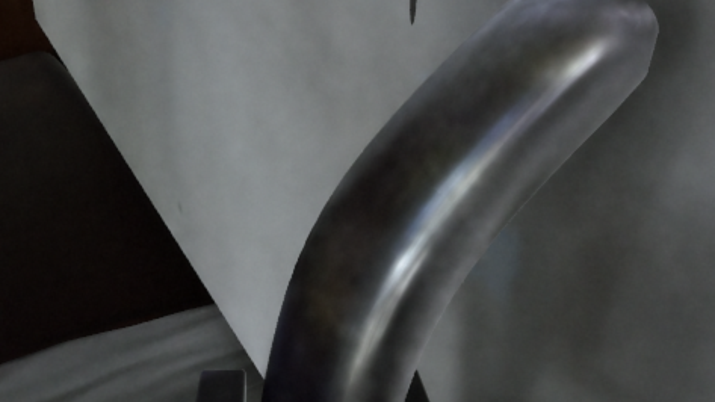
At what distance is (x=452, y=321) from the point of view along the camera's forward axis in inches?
7.12

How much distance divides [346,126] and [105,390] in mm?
212

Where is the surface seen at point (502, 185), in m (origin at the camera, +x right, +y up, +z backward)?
(0.016, 0.002, -0.087)

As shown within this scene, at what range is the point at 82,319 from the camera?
1.405 ft

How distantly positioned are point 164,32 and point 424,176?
29.8cm

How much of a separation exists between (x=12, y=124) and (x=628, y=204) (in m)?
0.685

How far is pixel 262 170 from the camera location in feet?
0.901

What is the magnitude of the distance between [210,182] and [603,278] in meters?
0.231

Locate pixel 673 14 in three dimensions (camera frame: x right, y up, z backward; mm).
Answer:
(44, 26, -112)

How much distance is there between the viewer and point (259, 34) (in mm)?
250

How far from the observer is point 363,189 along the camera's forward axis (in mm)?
94

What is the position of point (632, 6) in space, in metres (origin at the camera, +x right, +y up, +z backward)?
(0.031, 0.022, -0.091)

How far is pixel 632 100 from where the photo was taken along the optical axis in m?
0.122

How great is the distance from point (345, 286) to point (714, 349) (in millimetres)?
62

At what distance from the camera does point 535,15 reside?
9.4 cm

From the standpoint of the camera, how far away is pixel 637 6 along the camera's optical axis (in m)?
0.091

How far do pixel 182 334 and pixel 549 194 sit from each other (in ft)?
0.895

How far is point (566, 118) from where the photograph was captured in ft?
0.286
